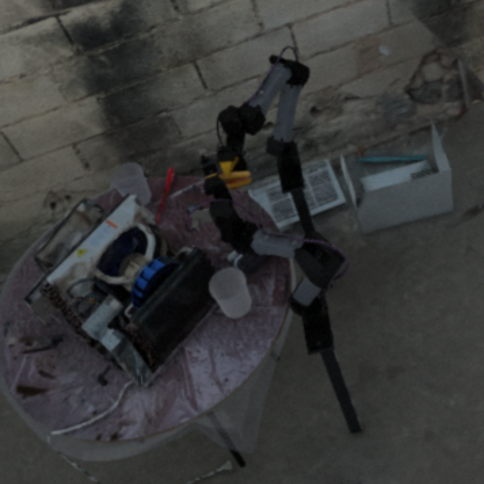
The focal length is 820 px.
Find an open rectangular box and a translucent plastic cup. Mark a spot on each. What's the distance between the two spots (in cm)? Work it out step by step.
Open rectangular box: at (389, 210), depth ≈ 343.1 cm
Translucent plastic cup: at (235, 292), depth ≈ 254.2 cm
Offset across the image ≈ 60.7 cm
Depth offset = 343.1 - 254.2 = 88.9 cm
Total distance = sqrt(offset across the image^2 + depth offset^2) = sqrt(60.7^2 + 88.9^2) = 107.6 cm
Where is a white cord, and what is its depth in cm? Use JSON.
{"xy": [229, 464], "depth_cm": 298.5}
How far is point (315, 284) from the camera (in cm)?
211.7
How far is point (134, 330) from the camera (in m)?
2.269
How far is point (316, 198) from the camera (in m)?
3.653
